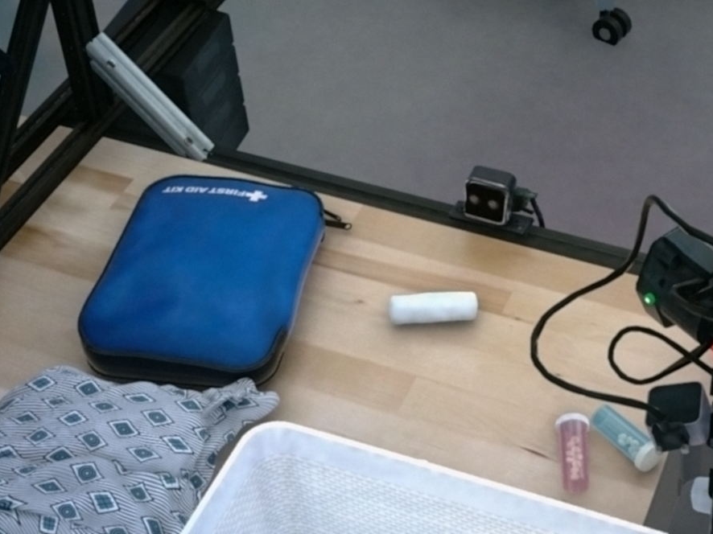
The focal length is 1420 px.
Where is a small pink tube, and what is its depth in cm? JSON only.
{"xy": [577, 435], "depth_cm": 116.4}
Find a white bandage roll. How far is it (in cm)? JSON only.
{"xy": [427, 305], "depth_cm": 126.9}
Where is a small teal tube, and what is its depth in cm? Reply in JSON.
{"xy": [616, 429], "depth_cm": 117.2}
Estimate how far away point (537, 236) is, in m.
1.37
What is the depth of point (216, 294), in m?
1.23
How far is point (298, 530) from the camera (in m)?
0.99
